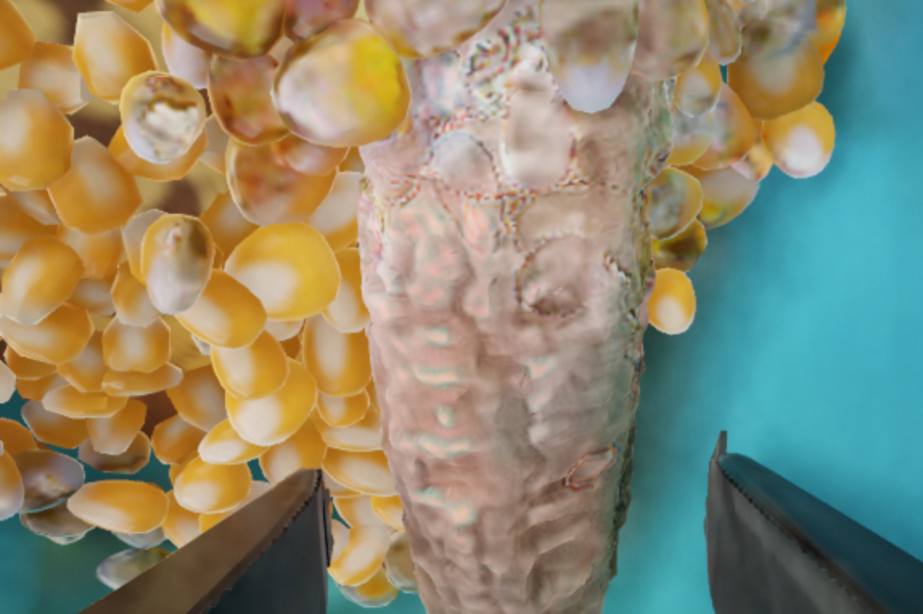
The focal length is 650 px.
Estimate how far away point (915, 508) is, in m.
0.072
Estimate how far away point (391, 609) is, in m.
0.113
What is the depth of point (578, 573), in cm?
7.6
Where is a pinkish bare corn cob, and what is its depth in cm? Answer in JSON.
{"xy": [467, 402], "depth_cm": 6.5}
